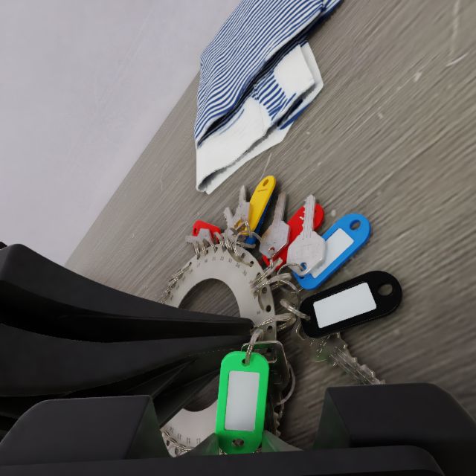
lateral correction for the yellow plastic key tag located at (260, 201) = right by 2 cm
nearest fingertip candidate the black plastic key tag located at (355, 302) vs the blue plastic key tag located at (340, 248) = the black plastic key tag
fingertip approach distance the yellow plastic key tag located at (260, 201) = 10 cm
